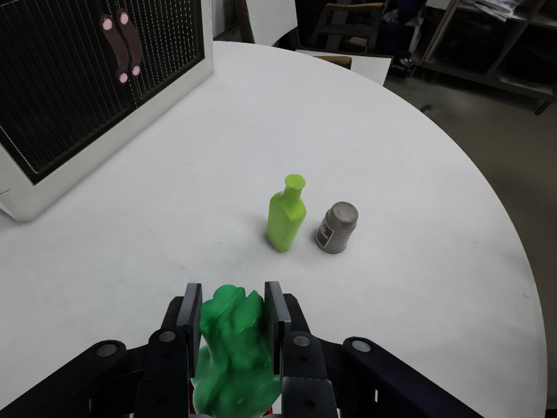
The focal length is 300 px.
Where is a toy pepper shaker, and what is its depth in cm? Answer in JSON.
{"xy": [326, 239], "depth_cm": 37.8}
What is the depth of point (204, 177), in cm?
47.2
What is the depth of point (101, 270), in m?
0.371
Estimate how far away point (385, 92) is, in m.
0.633
